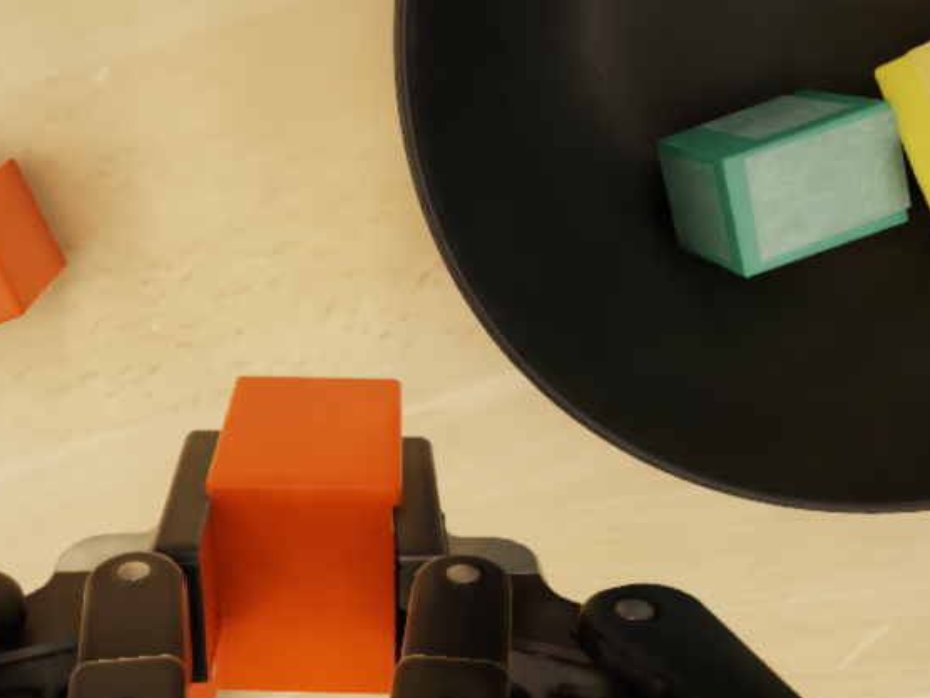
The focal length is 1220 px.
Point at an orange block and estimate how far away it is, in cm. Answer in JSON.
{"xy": [301, 456], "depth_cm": 17.5}
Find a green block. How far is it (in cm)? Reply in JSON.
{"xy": [798, 203], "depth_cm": 22.6}
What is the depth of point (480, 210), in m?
0.227
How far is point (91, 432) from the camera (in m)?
0.306
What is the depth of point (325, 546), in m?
0.171
